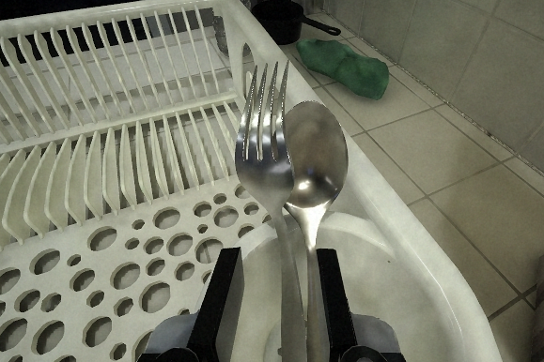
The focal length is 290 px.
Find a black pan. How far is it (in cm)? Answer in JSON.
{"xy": [287, 13], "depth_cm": 52.6}
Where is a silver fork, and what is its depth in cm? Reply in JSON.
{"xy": [269, 188], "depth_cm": 12.8}
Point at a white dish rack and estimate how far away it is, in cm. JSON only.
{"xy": [50, 199], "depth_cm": 24.7}
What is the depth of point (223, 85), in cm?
41.9
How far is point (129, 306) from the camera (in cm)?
22.7
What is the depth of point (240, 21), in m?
0.297
